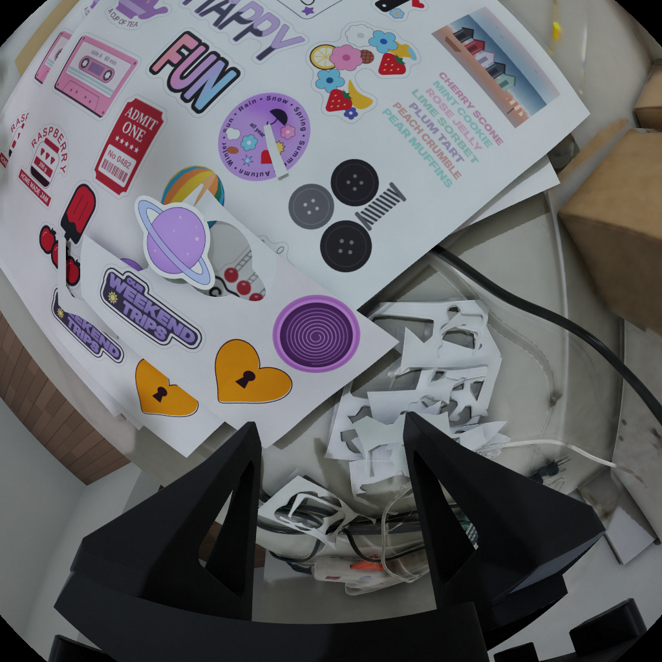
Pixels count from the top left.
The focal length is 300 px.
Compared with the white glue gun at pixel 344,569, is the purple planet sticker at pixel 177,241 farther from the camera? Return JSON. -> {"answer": false}
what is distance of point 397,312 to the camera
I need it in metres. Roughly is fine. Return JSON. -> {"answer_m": 0.14}
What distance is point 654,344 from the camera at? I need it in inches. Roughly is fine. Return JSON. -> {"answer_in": 4}
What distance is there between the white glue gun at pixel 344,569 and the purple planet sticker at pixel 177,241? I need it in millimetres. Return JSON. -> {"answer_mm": 332}
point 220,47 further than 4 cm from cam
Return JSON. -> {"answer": true}
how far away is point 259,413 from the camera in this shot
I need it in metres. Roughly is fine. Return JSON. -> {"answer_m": 0.15}
